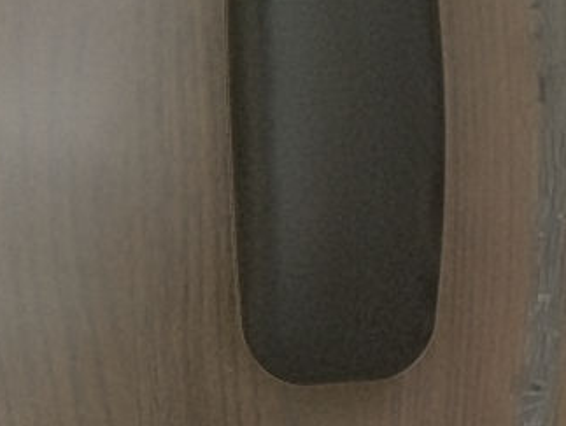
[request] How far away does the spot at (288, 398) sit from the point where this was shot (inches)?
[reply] 8.7
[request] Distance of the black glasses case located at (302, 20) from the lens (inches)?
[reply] 6.7
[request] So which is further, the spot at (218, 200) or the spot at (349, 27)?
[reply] spot at (218, 200)
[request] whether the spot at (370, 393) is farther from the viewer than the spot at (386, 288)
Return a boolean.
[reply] true
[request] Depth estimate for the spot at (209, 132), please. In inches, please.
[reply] 8.2
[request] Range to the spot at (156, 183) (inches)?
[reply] 8.1
